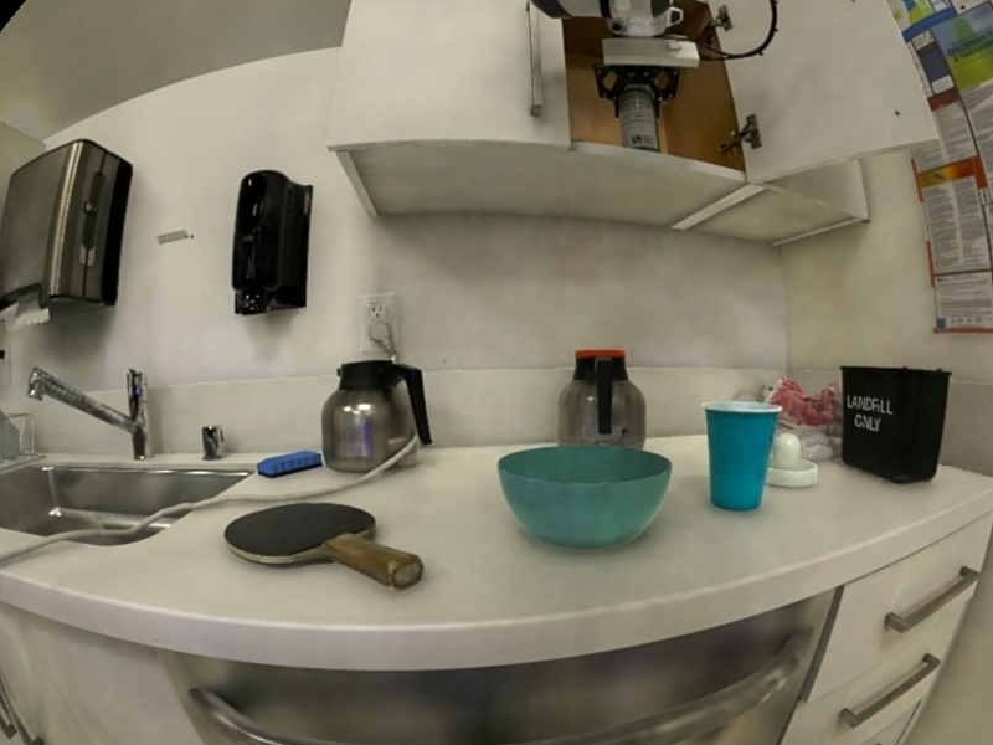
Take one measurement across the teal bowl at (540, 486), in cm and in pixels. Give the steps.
True size ≈ 14.5 cm
Opposite edges: (504, 497), (665, 497)
Size in pixels = 665 - 504 = 161 px
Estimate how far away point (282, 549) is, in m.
0.332
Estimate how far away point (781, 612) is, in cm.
30.8
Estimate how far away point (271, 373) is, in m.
0.810
